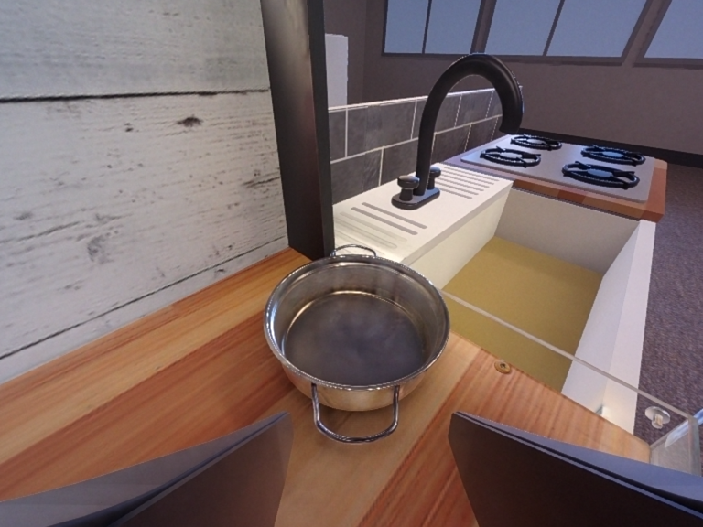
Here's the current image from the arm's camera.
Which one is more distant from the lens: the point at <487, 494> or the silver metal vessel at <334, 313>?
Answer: The silver metal vessel at <334, 313>.
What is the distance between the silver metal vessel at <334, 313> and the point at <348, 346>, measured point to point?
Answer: Roughly 2.8 centimeters.
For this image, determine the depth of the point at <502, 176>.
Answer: Roughly 42.7 centimeters.
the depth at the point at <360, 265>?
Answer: Roughly 19.4 centimeters.
